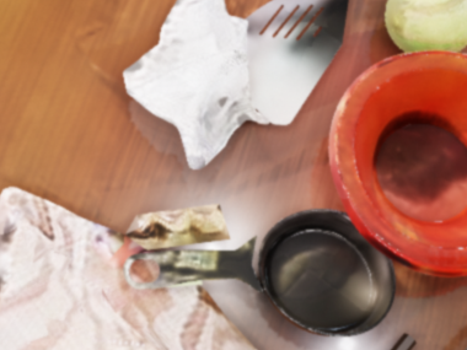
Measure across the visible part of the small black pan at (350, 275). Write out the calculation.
Actual size ≈ 8.9 cm
Edges: (275, 224), (374, 326)
Size in the image = sqrt((374 - 275)^2 + (326 - 224)^2) = 142 px
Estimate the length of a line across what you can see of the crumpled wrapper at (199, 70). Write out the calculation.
Actual size ≈ 9.1 cm
Edges: (162, 27), (243, 122)
Size in the image = sqrt((243 - 162)^2 + (122 - 27)^2) = 125 px
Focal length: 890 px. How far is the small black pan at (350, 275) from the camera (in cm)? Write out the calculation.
Depth = focal length * actual size / size in the image = 890 * 8.9 / 142 = 55.8 cm
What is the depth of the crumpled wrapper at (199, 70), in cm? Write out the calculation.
Depth = focal length * actual size / size in the image = 890 * 9.1 / 125 = 64.8 cm
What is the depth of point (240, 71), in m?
0.65
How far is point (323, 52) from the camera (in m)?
0.67
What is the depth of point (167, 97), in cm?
62.6
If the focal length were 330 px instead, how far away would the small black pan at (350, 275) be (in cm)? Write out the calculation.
Depth = focal length * actual size / size in the image = 330 * 8.9 / 142 = 20.7 cm
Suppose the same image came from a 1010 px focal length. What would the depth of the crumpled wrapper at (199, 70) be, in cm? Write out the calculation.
Depth = focal length * actual size / size in the image = 1010 * 9.1 / 125 = 73.5 cm
